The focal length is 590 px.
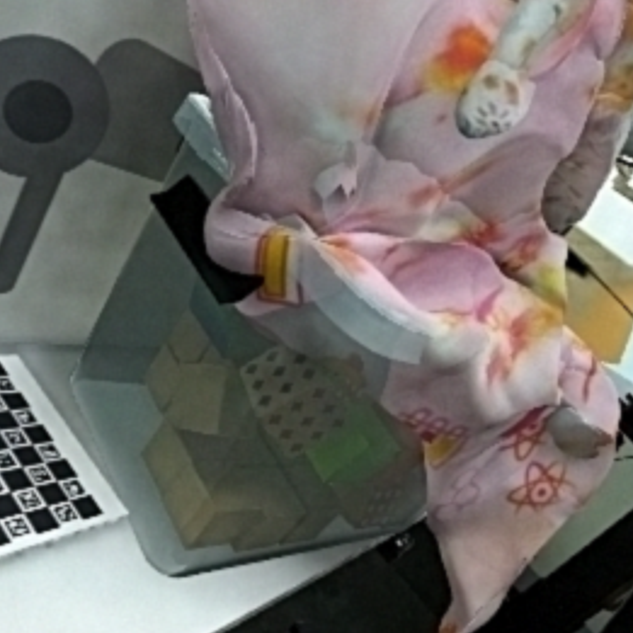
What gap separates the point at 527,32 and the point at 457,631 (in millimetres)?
418

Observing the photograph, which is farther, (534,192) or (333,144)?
(534,192)

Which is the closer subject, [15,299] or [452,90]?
[452,90]

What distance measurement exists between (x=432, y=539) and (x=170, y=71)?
2050mm

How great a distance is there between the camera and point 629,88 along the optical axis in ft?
1.271

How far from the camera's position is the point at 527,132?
1.266 ft

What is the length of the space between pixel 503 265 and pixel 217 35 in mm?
237

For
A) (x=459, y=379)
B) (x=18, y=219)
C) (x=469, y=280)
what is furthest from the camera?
(x=18, y=219)

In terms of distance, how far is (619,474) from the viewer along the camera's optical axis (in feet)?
6.885

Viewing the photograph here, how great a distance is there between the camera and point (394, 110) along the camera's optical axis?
1.227ft

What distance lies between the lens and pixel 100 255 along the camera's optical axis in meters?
0.557

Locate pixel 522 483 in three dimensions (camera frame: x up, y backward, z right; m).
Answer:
(-0.141, -0.488, 0.170)

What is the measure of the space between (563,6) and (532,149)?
7.5 cm

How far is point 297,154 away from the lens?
365 mm

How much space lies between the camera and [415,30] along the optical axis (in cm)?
35.8

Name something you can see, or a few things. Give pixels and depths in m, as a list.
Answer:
- translucent plastic bin (219, 425): 0.401 m
- pink patterned blanket (369, 64): 0.354 m

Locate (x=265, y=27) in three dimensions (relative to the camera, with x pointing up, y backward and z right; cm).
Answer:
(15.5, -35.4, -2.9)

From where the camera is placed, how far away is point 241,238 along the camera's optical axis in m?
0.377
